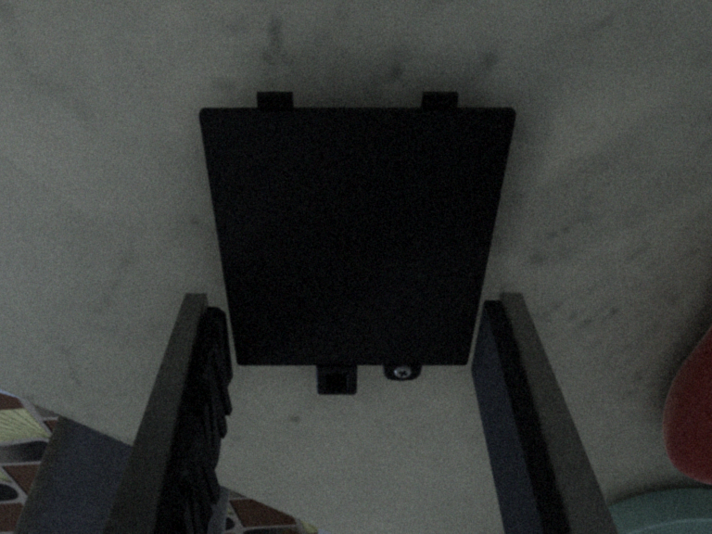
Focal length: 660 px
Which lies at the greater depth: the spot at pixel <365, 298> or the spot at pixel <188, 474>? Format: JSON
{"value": "spot at pixel <365, 298>"}
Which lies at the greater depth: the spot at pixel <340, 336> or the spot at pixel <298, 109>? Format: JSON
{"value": "spot at pixel <340, 336>"}
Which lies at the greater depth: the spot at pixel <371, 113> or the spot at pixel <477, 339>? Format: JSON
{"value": "spot at pixel <477, 339>"}
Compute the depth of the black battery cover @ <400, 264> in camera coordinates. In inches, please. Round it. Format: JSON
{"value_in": 4}
